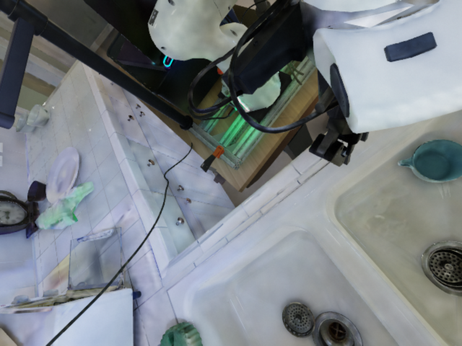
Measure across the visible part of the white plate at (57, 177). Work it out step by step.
Physical size ≈ 25.6 cm
Opposite edges: (51, 203), (73, 147)
Apparent size = √((73 - 51)² + (203 - 147)²) = 60 px
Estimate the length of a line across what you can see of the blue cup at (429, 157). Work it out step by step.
Physical size ≈ 9.7 cm
Opposite edges: (429, 140), (429, 181)
Apparent size = 181 - 140 = 41 px
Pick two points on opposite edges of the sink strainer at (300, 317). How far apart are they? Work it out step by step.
Physical size ≈ 8.0 cm
Opposite edges: (288, 330), (309, 309)
Apparent size = √((309 - 288)² + (330 - 309)²) = 30 px
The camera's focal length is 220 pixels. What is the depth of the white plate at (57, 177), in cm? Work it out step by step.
Distance = focal length × physical size / apparent size = 220 × 25.6 / 60 = 93.9 cm
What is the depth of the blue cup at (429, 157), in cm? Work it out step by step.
Distance = focal length × physical size / apparent size = 220 × 9.7 / 41 = 52.0 cm
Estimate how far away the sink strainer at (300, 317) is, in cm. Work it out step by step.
Distance = focal length × physical size / apparent size = 220 × 8.0 / 30 = 58.7 cm
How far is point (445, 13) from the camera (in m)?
0.11
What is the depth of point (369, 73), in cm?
11.6
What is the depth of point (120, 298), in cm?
57.3
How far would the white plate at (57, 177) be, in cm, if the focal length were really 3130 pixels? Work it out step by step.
Distance = focal length × physical size / apparent size = 3130 × 25.6 / 60 = 1335.5 cm
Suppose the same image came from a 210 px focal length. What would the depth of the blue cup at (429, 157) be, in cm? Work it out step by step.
Distance = focal length × physical size / apparent size = 210 × 9.7 / 41 = 49.7 cm
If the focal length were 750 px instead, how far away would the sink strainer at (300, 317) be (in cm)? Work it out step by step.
Distance = focal length × physical size / apparent size = 750 × 8.0 / 30 = 200.0 cm
